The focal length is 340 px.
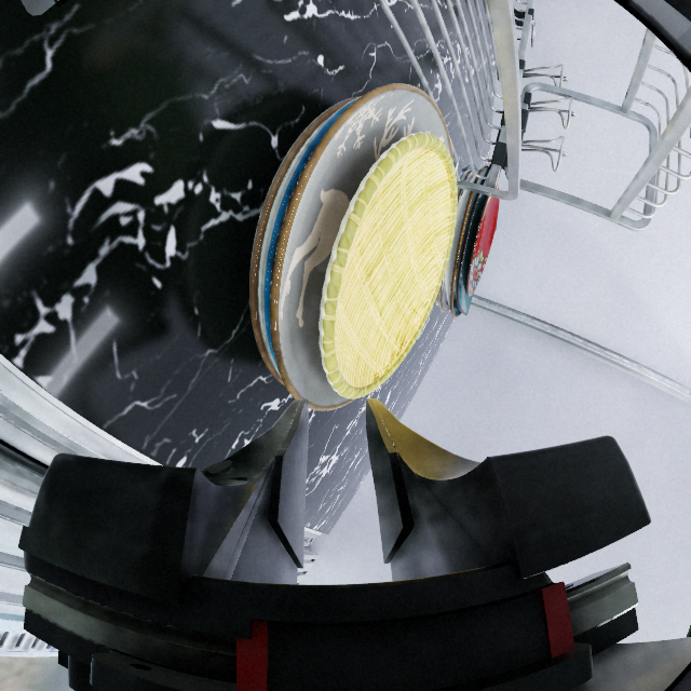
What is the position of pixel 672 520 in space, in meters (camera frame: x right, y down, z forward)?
(0.767, 0.412, 0.441)

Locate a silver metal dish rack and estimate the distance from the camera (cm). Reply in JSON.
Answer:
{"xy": [509, 69], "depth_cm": 11.8}

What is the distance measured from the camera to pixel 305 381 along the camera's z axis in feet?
0.61

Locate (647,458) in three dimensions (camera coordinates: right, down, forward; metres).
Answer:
(0.730, 0.273, 0.549)

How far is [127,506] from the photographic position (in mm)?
25

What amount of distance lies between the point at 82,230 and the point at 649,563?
974mm

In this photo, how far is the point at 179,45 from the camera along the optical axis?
0.08 meters

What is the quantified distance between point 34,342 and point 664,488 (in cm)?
102.3

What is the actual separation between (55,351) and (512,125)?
0.27 metres

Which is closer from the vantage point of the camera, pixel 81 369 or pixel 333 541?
pixel 81 369

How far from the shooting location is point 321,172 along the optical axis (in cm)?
13.1

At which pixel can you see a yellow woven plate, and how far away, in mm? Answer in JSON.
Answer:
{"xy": [381, 260], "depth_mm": 207}

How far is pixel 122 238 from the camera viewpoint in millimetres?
99

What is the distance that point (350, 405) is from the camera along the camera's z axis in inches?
14.84

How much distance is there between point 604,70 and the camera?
29.9 centimetres

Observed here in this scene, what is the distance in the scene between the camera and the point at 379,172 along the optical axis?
13.5cm

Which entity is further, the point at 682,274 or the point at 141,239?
the point at 682,274

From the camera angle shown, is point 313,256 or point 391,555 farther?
point 313,256

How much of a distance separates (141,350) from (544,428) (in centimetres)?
78.0
